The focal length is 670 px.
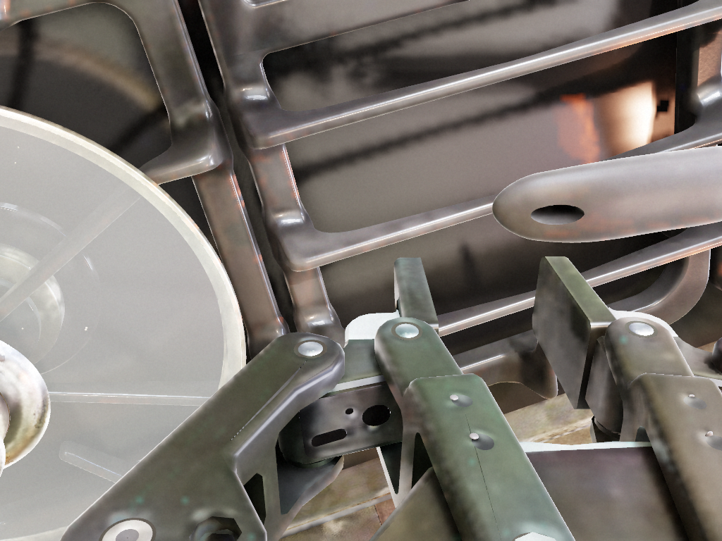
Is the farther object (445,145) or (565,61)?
(445,145)

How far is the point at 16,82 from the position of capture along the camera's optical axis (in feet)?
0.819

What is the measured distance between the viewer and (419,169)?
30.6 centimetres

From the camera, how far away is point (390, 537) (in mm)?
82

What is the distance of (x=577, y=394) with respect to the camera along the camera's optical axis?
141mm

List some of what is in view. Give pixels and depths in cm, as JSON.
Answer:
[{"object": "grate", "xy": [697, 66], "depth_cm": 28.7}, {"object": "pan", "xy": [594, 217], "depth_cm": 20.0}]

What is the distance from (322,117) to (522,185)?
0.075 meters

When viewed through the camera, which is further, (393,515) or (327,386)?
(327,386)

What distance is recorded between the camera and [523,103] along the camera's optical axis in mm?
304

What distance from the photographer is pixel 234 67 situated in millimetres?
241

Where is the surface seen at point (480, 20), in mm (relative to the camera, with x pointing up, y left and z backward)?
(106, -51, -282)

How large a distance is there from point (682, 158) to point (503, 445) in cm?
15.5

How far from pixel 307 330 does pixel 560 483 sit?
0.682 feet

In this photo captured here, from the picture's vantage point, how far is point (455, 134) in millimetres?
303

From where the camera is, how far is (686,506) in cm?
8.2

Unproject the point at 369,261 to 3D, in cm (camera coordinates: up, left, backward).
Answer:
(0.4, -0.4, -32.1)

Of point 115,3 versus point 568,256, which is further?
point 568,256

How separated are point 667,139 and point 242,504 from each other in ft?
0.836
